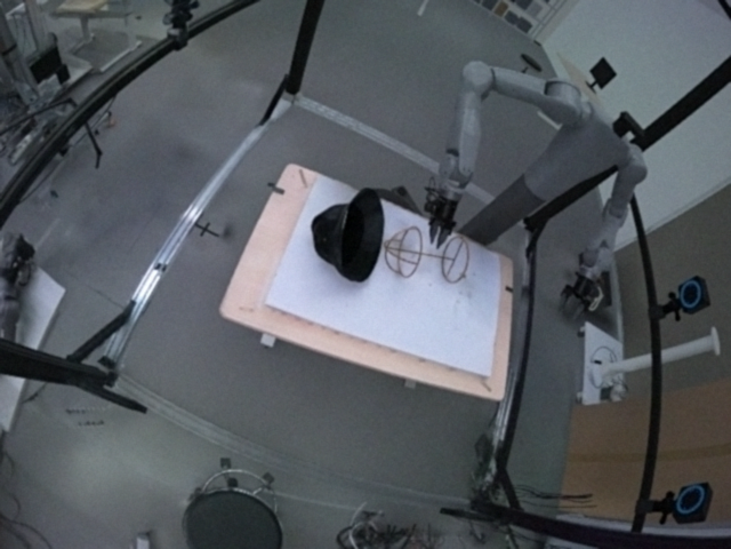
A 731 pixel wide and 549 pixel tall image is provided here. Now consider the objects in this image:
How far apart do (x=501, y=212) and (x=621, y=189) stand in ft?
1.726

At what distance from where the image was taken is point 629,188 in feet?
2.965

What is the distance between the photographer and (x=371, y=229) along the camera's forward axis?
1.042 m

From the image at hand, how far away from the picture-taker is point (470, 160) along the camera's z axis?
0.880m

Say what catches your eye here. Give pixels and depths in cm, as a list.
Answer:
- black bucket hat [335, 236]: 83.1 cm

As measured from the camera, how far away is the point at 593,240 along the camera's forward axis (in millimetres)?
983

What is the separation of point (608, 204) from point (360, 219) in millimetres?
1042

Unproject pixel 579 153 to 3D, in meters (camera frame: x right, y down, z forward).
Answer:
(0.714, -0.402, 0.860)

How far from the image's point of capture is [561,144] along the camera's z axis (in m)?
0.889

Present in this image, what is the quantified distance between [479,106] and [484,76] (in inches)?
4.02

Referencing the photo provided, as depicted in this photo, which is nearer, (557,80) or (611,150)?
(557,80)

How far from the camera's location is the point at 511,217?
1.271m

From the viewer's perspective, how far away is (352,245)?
102.4cm

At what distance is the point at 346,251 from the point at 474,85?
2.159 feet

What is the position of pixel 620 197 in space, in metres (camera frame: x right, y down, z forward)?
(1.006, -0.304, 0.969)

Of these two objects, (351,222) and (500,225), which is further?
(500,225)

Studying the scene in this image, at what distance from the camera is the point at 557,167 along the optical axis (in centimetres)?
94.9

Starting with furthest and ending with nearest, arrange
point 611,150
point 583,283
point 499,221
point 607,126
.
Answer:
1. point 499,221
2. point 583,283
3. point 611,150
4. point 607,126
